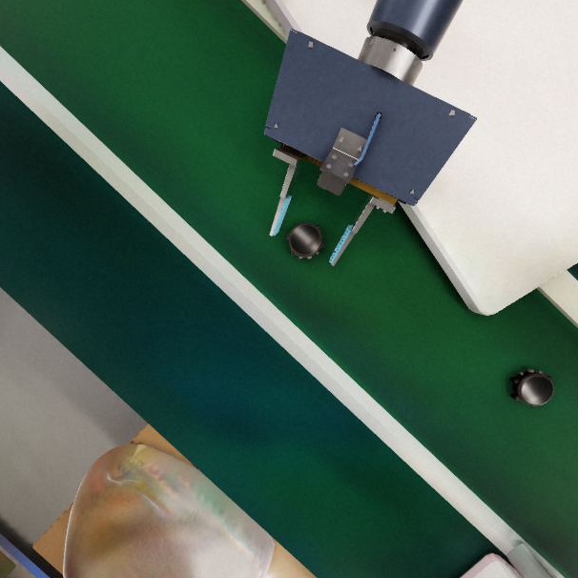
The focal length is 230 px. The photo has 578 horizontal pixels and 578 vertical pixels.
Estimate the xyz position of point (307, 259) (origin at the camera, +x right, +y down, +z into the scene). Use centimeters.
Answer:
(2.5, -4.1, 32.2)

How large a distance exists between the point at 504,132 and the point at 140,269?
1.586ft

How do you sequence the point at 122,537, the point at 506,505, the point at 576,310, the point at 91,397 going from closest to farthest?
the point at 576,310 < the point at 506,505 < the point at 122,537 < the point at 91,397

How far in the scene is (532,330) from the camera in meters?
0.315

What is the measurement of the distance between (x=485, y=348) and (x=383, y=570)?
0.366 meters

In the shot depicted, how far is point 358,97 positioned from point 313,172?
0.408 ft

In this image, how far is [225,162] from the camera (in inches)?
12.44

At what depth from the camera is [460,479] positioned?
0.339 meters

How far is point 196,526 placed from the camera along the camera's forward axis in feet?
1.483

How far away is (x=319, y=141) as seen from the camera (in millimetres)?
212

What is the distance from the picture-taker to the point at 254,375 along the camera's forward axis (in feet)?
1.102

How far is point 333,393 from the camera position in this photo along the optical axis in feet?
1.084

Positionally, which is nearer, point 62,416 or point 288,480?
point 288,480

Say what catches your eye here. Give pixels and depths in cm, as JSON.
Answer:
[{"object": "black watch case", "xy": [308, 242], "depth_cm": 30.3}]

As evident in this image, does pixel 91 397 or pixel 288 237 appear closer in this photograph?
pixel 288 237

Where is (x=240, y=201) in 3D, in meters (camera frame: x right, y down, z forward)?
(-0.067, -0.121, 0.320)

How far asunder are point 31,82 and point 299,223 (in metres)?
0.416

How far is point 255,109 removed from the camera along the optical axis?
30.8 centimetres
